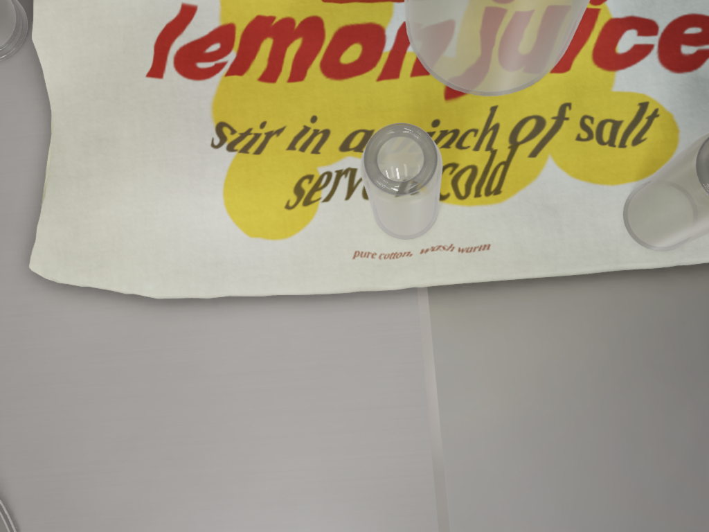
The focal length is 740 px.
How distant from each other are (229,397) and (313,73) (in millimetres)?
216

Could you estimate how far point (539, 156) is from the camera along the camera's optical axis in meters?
0.460

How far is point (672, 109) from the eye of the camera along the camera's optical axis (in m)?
0.454

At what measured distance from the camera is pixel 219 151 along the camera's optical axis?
1.568 feet

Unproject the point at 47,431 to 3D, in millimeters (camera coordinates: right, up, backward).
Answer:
(-199, -107, -479)

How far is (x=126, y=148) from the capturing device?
1.585 feet

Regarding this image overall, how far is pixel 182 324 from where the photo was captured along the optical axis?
48.0 cm

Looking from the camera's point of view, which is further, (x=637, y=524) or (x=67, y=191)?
(x=67, y=191)

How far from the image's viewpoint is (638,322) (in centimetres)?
45.4

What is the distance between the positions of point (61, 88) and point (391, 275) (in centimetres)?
25.3

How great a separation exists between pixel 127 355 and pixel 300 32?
0.238m

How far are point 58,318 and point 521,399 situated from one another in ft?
0.997

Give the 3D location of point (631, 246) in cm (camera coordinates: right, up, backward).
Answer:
(16.8, 1.2, -45.0)

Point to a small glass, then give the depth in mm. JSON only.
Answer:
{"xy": [390, 161], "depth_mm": 349}

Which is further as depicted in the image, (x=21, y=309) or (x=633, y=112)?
(x=21, y=309)

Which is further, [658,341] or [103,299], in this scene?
[103,299]

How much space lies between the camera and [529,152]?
461 mm

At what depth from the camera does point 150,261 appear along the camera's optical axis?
1.545 ft
